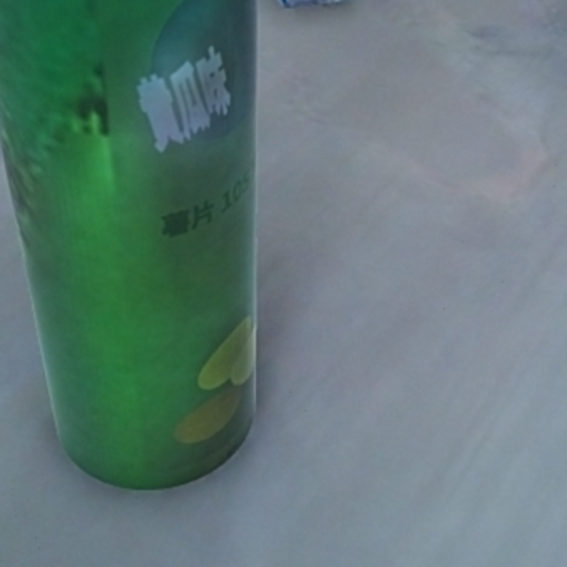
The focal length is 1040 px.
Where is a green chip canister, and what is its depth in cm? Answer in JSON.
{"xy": [149, 362], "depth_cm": 28.9}
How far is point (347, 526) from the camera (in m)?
0.324
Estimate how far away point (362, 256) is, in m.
0.417
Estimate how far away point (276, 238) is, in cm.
42.1
